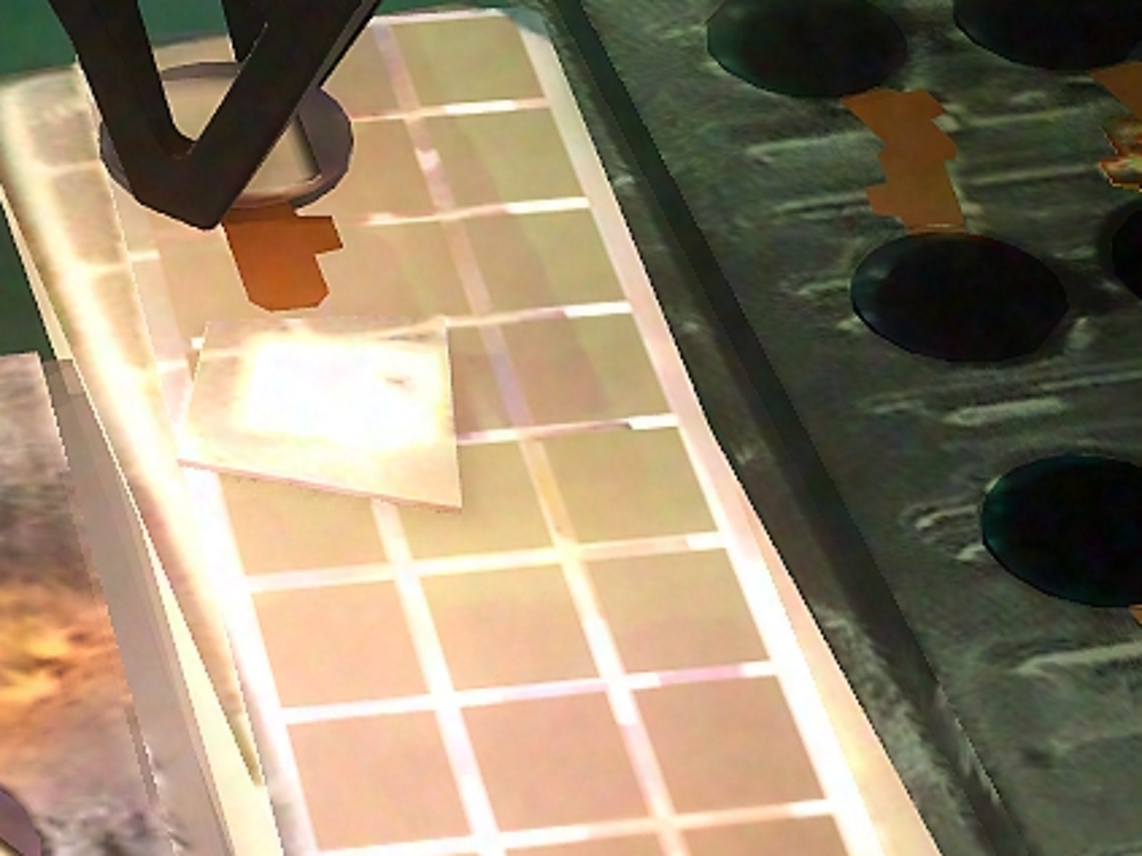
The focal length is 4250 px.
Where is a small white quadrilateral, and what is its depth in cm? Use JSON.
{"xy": [376, 387], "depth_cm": 74.6}
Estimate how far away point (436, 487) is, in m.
0.726
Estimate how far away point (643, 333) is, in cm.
76.4
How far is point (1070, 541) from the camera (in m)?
0.760
